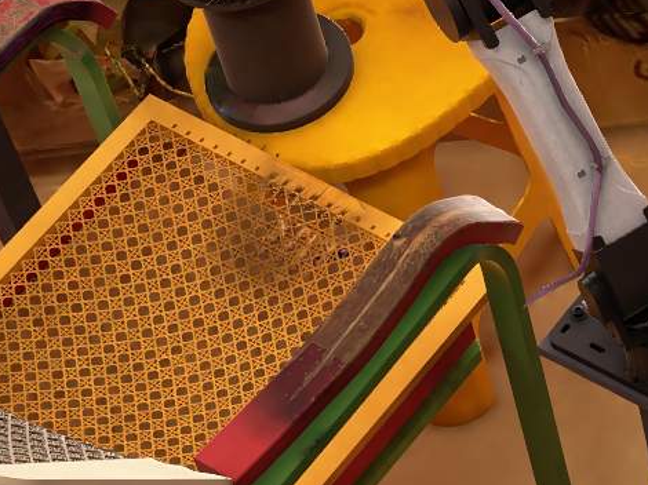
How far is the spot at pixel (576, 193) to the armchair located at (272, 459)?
0.34 m
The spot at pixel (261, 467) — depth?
2.39 m
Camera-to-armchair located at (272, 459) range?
2.40 m
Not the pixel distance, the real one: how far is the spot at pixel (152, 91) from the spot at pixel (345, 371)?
1.08 m
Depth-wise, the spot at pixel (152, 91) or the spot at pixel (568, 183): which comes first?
The spot at pixel (568, 183)
